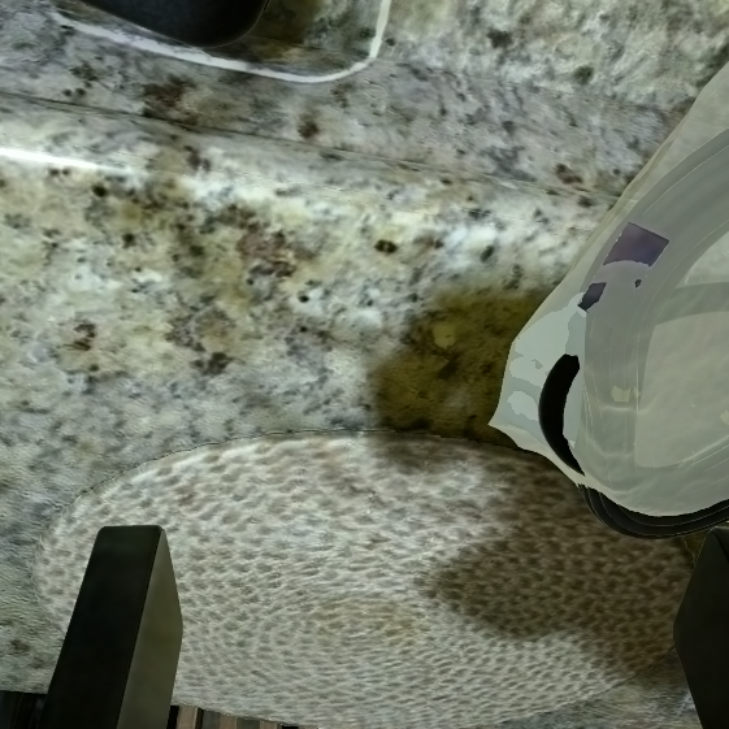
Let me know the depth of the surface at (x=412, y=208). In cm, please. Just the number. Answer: 27.3
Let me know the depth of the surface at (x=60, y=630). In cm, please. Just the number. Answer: 50.7
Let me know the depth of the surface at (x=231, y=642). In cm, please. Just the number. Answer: 51.5
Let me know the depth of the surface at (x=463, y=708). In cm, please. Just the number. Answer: 59.4
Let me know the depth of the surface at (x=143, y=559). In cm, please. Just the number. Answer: 9.1
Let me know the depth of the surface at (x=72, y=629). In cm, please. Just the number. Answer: 8.4
